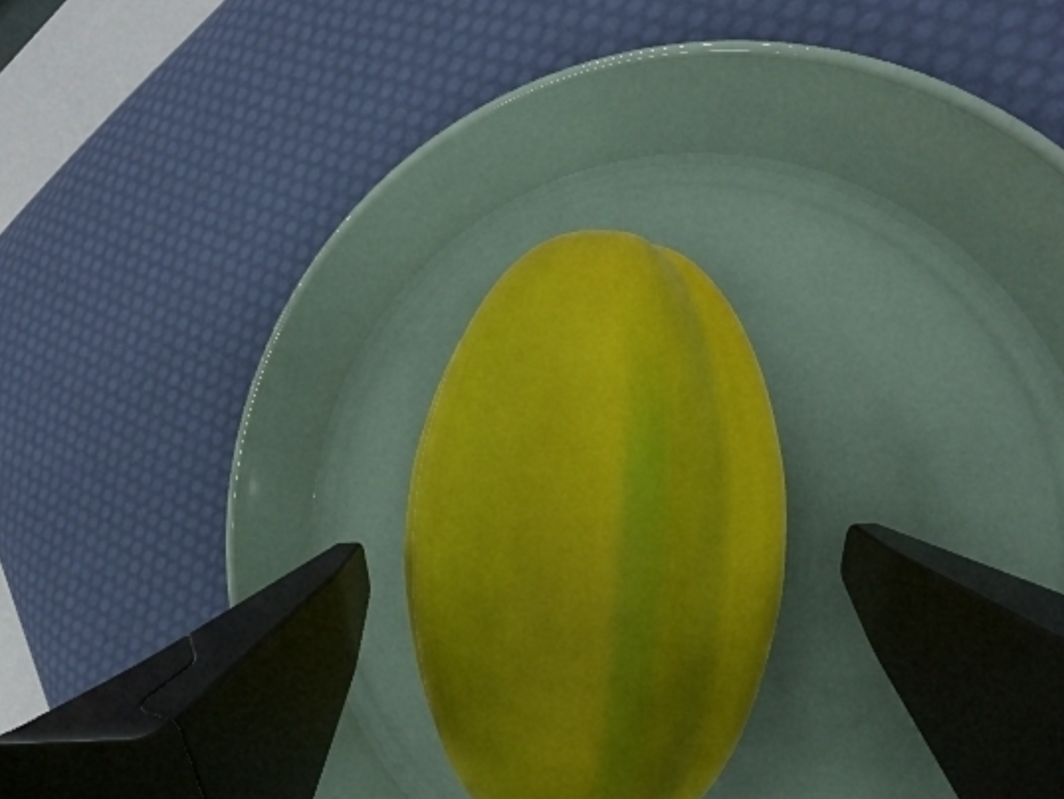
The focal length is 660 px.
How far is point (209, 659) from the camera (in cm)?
7.4
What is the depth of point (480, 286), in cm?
16.4
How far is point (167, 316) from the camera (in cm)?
20.7
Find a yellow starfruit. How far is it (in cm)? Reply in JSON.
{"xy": [581, 437], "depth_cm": 8.8}
